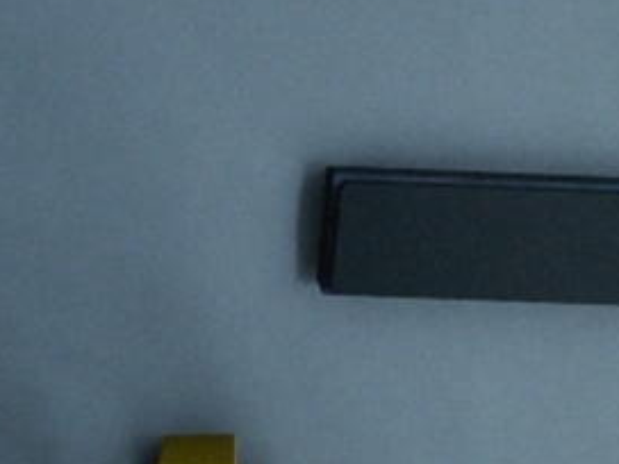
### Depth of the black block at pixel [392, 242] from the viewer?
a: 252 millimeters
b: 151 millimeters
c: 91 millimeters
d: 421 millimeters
c

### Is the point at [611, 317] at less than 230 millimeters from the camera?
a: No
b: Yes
b

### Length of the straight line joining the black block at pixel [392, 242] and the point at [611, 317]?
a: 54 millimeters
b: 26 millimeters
a

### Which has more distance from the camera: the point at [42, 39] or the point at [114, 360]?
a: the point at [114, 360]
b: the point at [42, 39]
a

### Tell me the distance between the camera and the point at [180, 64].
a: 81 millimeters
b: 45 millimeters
a

